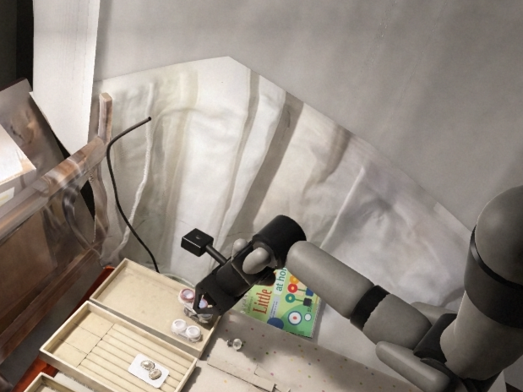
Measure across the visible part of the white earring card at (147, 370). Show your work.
Actual size ≈ 6.0 cm
Edge pixels: (132, 361), (163, 380)
Size in the image = √((163 − 132)² + (380 − 361)²) = 36 px
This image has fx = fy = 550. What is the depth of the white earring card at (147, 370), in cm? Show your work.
Depth = focal length × actual size / size in the image = 550 × 6.0 / 36 = 91.7 cm
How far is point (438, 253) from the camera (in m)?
1.087
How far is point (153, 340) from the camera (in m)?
0.951
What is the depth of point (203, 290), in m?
0.901
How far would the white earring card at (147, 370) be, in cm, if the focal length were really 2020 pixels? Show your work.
Depth = focal length × actual size / size in the image = 2020 × 6.0 / 36 = 336.7 cm
